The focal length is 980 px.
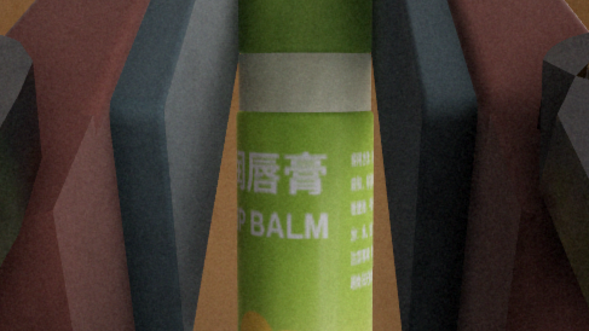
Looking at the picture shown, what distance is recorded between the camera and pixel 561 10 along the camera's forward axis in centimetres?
6.2

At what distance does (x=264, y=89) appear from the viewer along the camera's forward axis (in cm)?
10.1

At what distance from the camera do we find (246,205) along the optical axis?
104mm

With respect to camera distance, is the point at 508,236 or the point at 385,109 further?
the point at 385,109

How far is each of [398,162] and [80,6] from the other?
24mm

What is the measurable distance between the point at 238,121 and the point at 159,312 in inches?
1.80

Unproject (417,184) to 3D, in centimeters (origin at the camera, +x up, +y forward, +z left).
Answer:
(-0.1, 5.6, -0.7)

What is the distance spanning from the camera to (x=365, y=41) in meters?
0.10

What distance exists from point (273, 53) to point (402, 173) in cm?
3.7

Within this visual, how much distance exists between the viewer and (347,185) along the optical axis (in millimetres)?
101

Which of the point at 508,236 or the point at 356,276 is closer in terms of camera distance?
the point at 508,236

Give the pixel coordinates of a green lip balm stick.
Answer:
[310, 36]

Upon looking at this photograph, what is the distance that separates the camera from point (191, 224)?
0.216ft

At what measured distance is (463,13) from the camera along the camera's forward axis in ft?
0.20

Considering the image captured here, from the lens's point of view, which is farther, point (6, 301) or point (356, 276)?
point (356, 276)

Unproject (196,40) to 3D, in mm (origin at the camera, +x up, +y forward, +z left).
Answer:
(9, 68, 7)

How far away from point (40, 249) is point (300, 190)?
5.8 cm

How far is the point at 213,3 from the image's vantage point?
0.08 meters
